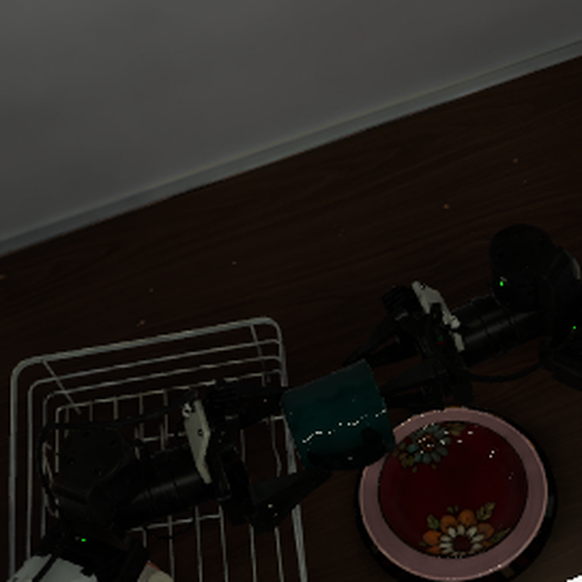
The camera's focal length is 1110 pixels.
Which is at less depth: the dark red bowl at pixel (454,499) or the dark teal mug at pixel (333,434)? Closer: the dark teal mug
How far is the surface at (211,374) beyond the pink plate at pixel (507,548) as seen from the camera? Depth difference is 24 centimeters.
depth from camera for the surface at (415,488) I'd estimate 118 centimeters.
How much depth separates the surface at (379,469) from the surface at (516,35)? I'd say 32 centimeters.
Estimate the distance from the camera to the surface at (241,24). About 138 centimeters from the camera.
From this vantage point, how far off is the surface at (501,56)? Maybe 155 centimeters.
the depth at the surface at (346,301)? 139 centimeters.
Please determine how far apart the dark teal mug at pixel (333,434) and the pink plate at pixel (507,548) are. approx 28 centimeters
